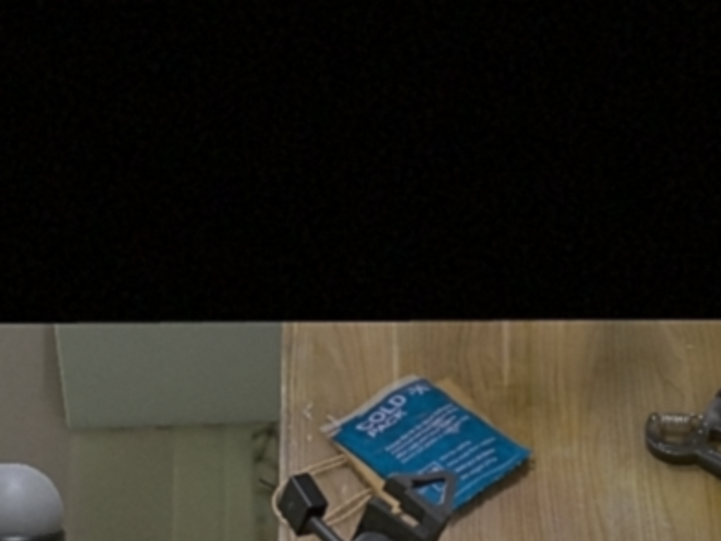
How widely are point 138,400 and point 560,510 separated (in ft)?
4.20

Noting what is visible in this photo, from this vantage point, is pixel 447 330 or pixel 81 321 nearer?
pixel 81 321

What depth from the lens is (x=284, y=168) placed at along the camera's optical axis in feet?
6.21

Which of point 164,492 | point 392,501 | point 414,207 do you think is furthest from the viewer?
point 164,492

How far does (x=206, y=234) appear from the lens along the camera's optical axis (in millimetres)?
1888

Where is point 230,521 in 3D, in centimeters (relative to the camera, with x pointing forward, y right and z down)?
(491.9, -15.8, 30.6)

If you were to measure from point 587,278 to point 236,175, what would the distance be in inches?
6.84

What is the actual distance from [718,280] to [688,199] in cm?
5.2

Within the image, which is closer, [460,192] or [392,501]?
[460,192]

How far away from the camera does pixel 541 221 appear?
6.158 ft

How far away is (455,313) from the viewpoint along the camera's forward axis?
192.5cm

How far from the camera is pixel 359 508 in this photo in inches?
149.82

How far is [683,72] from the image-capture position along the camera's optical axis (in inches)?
75.75

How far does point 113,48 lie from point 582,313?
26.1cm

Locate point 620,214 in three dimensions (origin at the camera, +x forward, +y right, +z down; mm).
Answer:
(1872, 121, -26)

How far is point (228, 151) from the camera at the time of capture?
6.225ft

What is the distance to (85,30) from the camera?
6.419 ft
